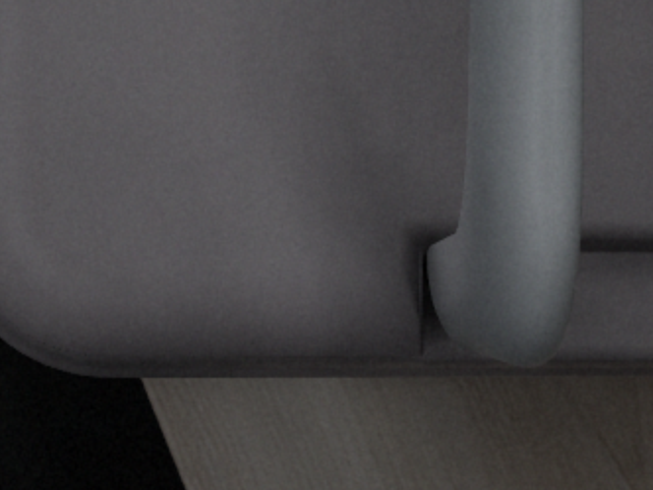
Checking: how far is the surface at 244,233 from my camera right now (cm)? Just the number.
21.1
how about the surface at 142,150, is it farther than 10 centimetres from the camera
Yes.
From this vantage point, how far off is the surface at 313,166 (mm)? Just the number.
212
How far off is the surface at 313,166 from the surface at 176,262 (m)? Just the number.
0.024
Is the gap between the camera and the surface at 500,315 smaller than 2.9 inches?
No.
